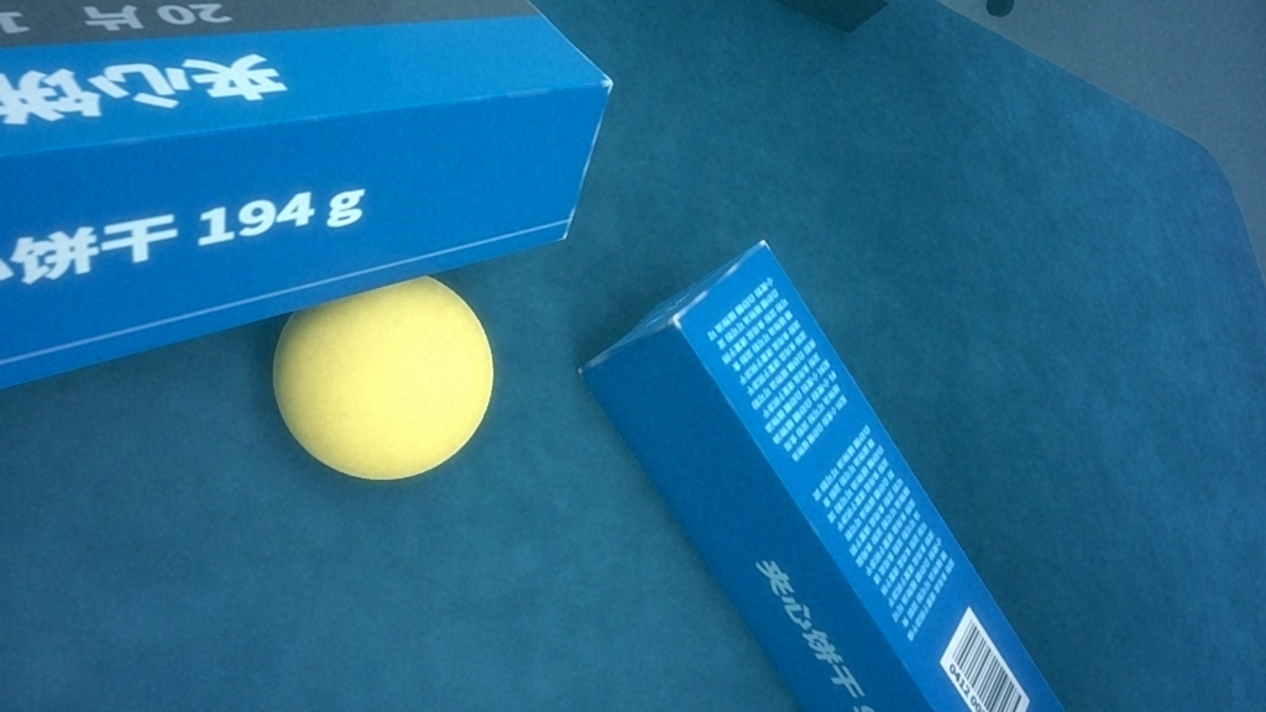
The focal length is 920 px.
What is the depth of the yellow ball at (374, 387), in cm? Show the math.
True size ≈ 4.7 cm
Opposite edges: (280, 412), (491, 356)
Apparent size = √((491 − 280)² + (412 − 356)²) = 218 px
Depth = focal length × true size ÷ apparent size = 920 × 4.7 ÷ 218 = 19.8 cm
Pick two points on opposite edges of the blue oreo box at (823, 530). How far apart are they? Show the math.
True size ≈ 6.6 cm
Opposite edges: (725, 594), (913, 474)
Apparent size = √((913 − 725)² + (594 − 474)²) = 223 px
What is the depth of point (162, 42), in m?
0.159
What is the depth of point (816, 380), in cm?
25.9
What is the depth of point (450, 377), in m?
0.201
